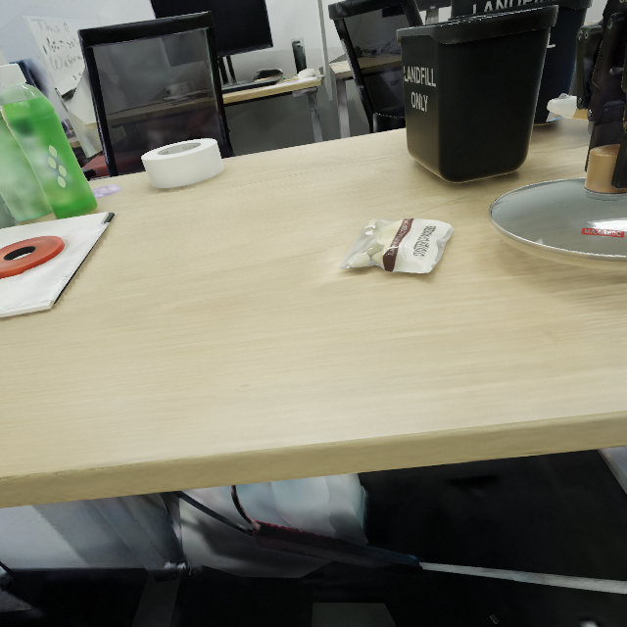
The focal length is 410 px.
Q1. nearer the camera? the black bin seen at (454, 62) or the red tape roll seen at (45, 248)
Return JSON.
A1. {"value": "black bin"}

Q2. Between the point at (473, 434) and the green bottle seen at (56, 170), which is nearer the lens? Return JSON.
A2. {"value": "point at (473, 434)"}

Q3. What's the range from the camera to the white tape roll seen at (179, 167) (meters)? Return JSON.
A3. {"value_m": 0.690}

